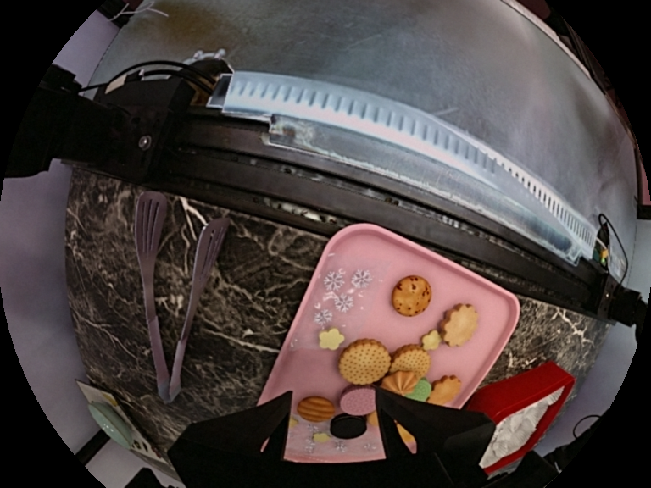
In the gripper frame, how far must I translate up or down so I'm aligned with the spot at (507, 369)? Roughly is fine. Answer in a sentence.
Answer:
In the gripper frame, the vertical correction needed to align with the spot at (507, 369) is 7 cm down.
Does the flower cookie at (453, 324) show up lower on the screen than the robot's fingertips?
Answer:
No.
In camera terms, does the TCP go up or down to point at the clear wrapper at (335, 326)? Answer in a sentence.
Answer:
I'd say up.
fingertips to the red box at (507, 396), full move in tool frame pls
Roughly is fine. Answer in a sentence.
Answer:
It's 21 cm to the right, 9 cm down and 6 cm forward.
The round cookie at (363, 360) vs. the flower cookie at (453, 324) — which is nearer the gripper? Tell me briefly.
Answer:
Should be the round cookie.
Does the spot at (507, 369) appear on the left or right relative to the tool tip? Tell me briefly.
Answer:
Right, judging by the image.
